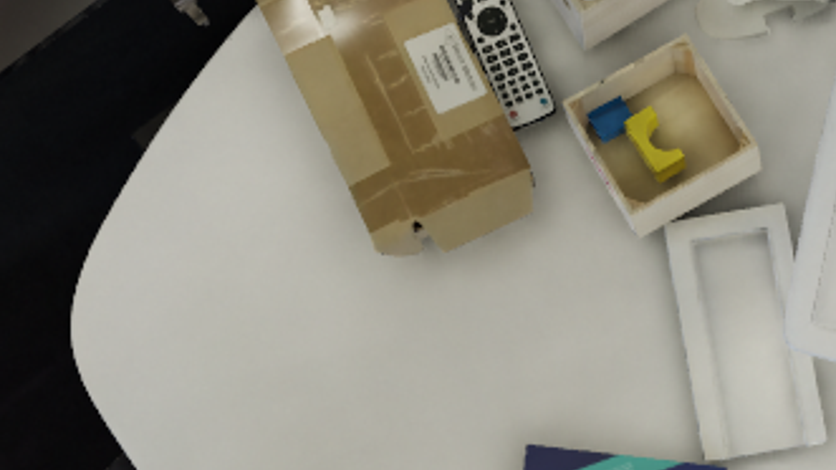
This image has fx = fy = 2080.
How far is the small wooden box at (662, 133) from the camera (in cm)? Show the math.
True size ≈ 14.2 cm
Edges: (624, 68), (703, 201)
Size in the image = √((703 − 624)² + (201 − 68)²) = 155 px
Distance from the camera = focal length × true size / size in the image = 2080 × 14.2 / 155 = 190.6 cm
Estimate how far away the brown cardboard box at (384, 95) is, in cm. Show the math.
True size ≈ 15.9 cm
Edges: (318, 127), (474, 53)
Size in the image = √((474 − 318)² + (127 − 53)²) = 173 px
Distance from the camera = focal length × true size / size in the image = 2080 × 15.9 / 173 = 191.2 cm
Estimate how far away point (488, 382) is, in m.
1.910
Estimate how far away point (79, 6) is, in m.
1.840
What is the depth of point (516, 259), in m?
1.933
